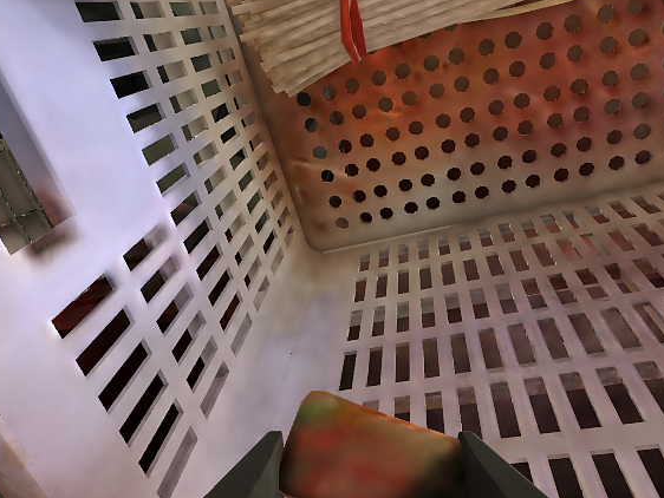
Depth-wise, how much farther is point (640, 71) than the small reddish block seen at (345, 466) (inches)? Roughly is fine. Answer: 10 inches.
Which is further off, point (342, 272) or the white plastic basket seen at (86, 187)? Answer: Point (342, 272).
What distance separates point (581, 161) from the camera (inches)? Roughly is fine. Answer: 15 inches.
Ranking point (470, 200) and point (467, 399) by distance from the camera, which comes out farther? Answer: Point (470, 200).
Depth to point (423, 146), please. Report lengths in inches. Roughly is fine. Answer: 16 inches.
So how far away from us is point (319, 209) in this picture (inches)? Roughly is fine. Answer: 17 inches.
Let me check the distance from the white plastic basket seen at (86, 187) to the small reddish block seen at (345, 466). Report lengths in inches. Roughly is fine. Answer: 6 inches.
